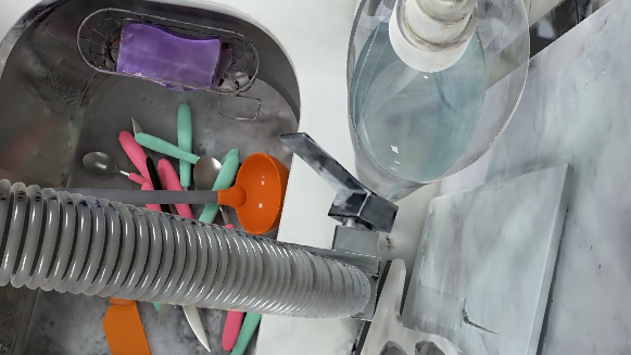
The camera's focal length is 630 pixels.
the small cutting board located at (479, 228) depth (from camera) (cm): 43
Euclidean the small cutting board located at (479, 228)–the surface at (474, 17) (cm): 18
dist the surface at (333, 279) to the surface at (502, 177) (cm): 24
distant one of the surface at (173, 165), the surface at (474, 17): surface at (173, 165)
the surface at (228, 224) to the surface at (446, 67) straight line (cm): 50
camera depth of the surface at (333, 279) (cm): 23
